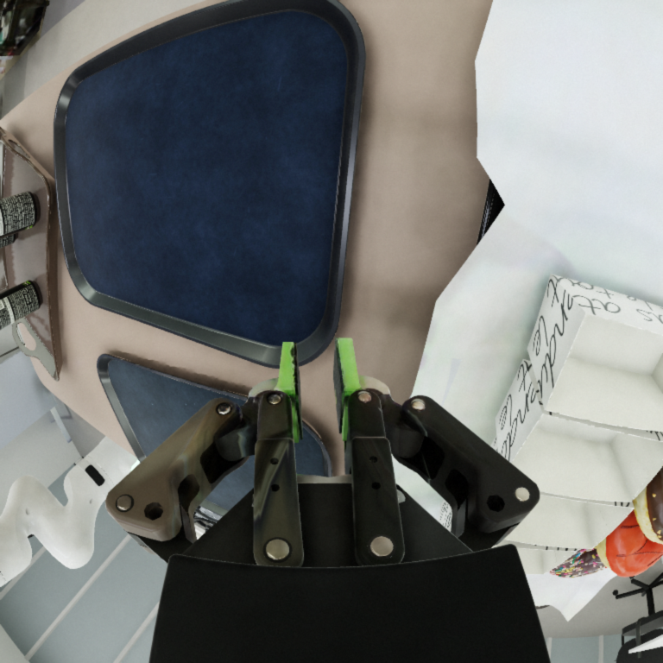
[request] how much deeper in the frame is the point at x=97, y=86 than the paper donut holder @ x=599, y=351
Use centimeters.
[reply] Approximately 4.0cm.
[request] Can you tell me whether the point at x=451, y=194 or the point at x=370, y=368 is closer to the camera?
[reply] The point at x=451, y=194.
[request] What's the camera's distance to the point at x=231, y=423, in centimeters?
[reply] Approximately 10.6cm.
[request] What's the camera depth reading for the dark blue tray @ x=230, y=205, in centimeters?
[reply] Approximately 21.3cm.
[request] Let me know the depth of the black drink can @ x=10, y=312. Use centimeters.
[reply] Approximately 33.6cm.
